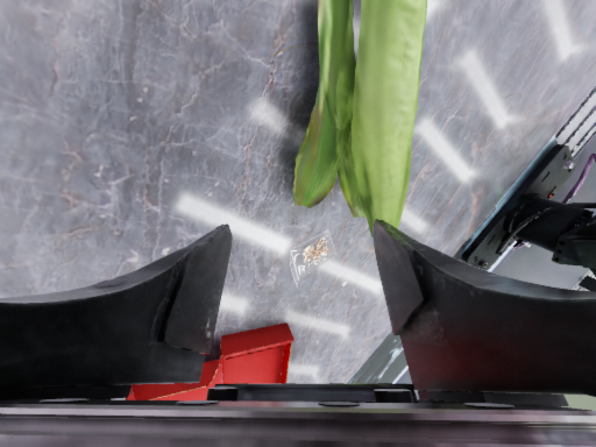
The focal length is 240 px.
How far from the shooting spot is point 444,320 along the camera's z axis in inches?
3.01

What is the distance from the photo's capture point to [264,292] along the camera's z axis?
0.859 ft

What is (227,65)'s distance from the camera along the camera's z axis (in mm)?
167

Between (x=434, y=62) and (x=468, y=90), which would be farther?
(x=468, y=90)

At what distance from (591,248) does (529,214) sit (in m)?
0.08

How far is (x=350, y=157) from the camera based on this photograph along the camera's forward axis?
0.19m

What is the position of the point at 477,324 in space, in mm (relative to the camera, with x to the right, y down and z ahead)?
(46, 26, 61)

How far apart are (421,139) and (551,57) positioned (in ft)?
0.59

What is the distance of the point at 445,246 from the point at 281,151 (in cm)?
27.8

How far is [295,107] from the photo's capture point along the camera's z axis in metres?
0.19

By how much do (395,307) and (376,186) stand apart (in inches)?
3.66

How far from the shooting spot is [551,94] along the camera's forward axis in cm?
28.8

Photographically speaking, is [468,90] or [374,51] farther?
[468,90]

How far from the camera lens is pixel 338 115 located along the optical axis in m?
0.18

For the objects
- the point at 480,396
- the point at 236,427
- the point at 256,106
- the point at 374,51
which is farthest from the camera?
the point at 256,106

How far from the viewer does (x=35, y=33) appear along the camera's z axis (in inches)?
5.18

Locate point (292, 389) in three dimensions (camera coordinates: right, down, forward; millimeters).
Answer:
(-2, 66, 95)
